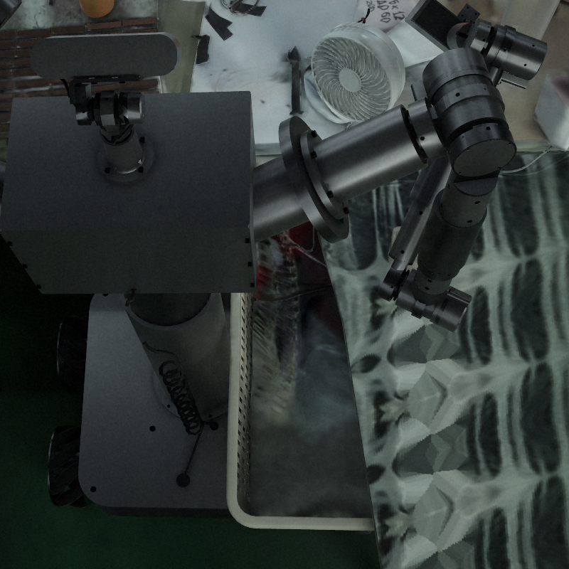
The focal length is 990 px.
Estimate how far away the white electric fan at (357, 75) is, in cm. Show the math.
Physical size ≈ 16.4 cm
Edge pixels: (312, 53), (398, 96)
Apparent size = √((398 − 312)² + (96 − 53)²) = 96 px
Depth = focal length × physical size / apparent size = 990 × 16.4 / 96 = 169.1 cm
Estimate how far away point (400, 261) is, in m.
1.435
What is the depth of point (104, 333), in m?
2.129
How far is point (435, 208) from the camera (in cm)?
124.0
